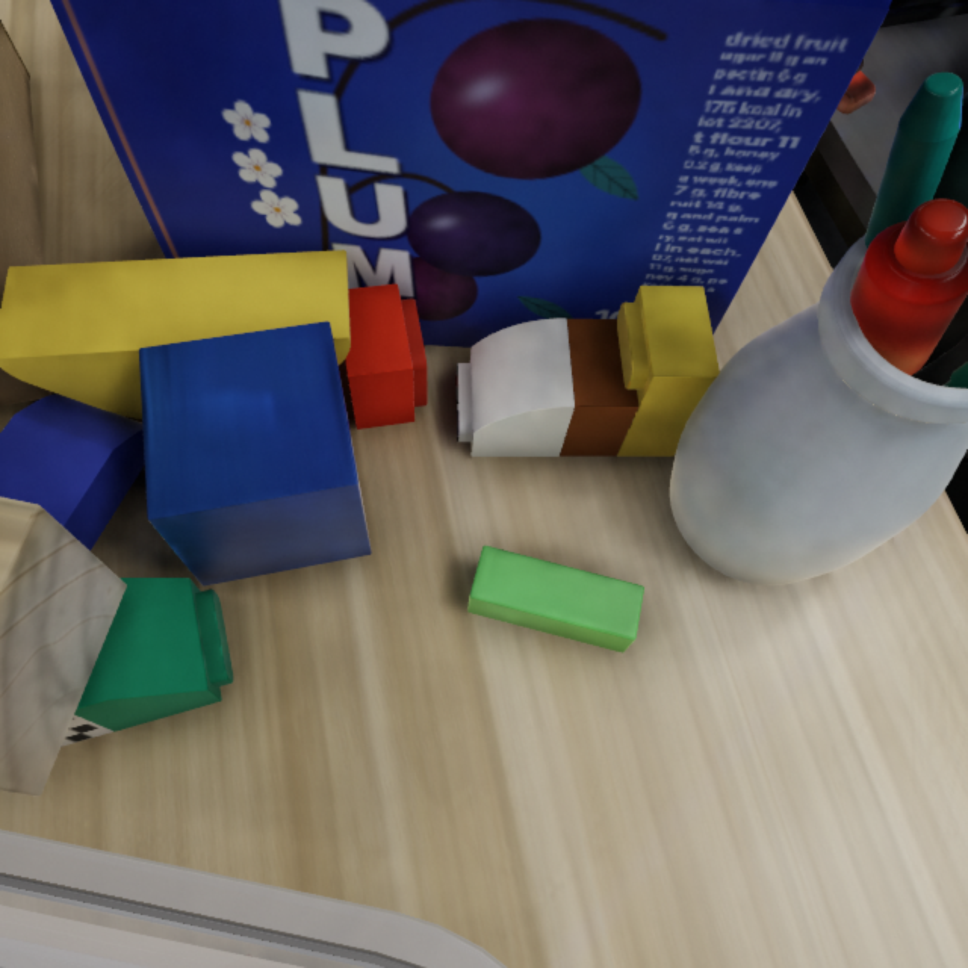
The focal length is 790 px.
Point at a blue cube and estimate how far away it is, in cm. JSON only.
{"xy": [259, 498], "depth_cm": 19.3}
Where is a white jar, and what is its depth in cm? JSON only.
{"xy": [867, 449], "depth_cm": 17.7}
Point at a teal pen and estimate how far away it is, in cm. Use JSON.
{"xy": [912, 139], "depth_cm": 14.1}
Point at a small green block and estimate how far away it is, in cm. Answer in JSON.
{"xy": [525, 596], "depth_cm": 22.3}
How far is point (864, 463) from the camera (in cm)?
18.0
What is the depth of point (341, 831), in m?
0.209
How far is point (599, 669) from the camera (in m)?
0.232
